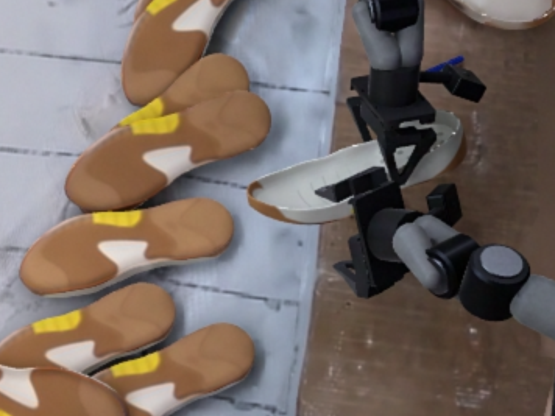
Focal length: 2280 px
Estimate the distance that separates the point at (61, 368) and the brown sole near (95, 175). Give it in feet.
Approx. 0.8 ft

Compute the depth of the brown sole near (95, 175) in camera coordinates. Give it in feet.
Approx. 9.1 ft

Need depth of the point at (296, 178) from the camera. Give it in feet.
Approx. 8.7 ft

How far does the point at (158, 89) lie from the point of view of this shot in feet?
Approx. 9.3 ft

